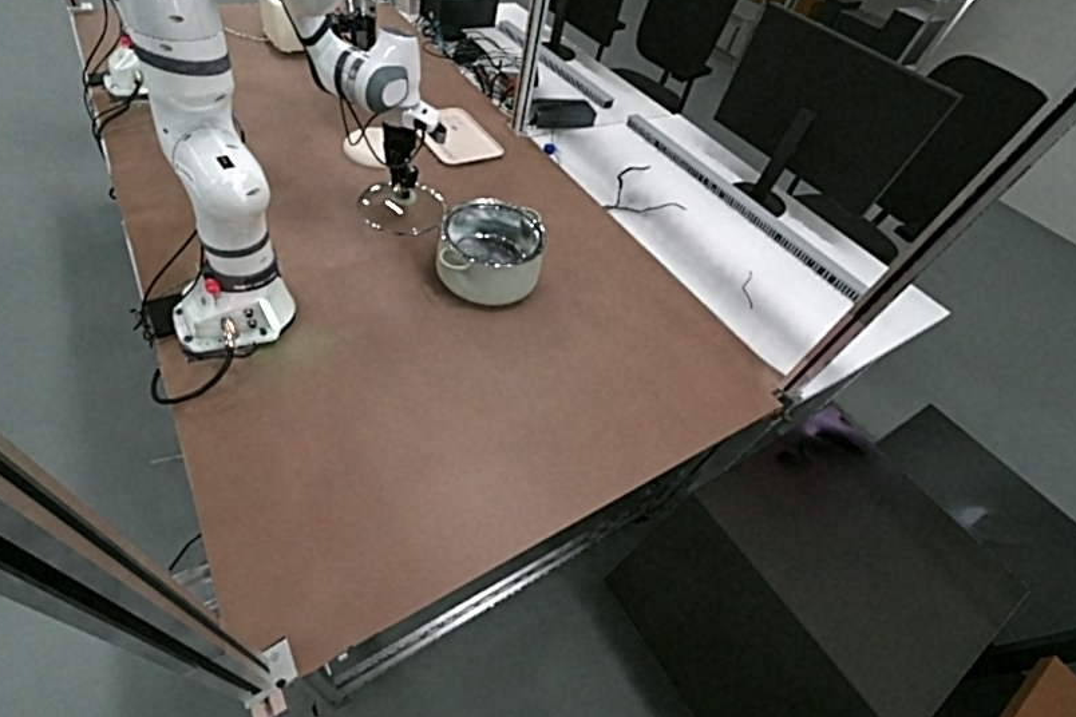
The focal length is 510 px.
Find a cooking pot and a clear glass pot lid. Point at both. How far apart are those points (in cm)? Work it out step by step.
Cooking pot: at (505, 246), depth ≈ 127.4 cm
Clear glass pot lid: at (398, 217), depth ≈ 124.9 cm
Gap across the image ≈ 27.0 cm
Depth gap = 127.4 − 124.9 = 2.5 cm
Distance = √(gap across the image² + depth gap²) = √(27.0² + 2.5²) = 27.1 cm
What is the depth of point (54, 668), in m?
1.252
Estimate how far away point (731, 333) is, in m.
1.273
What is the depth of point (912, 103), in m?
1.296
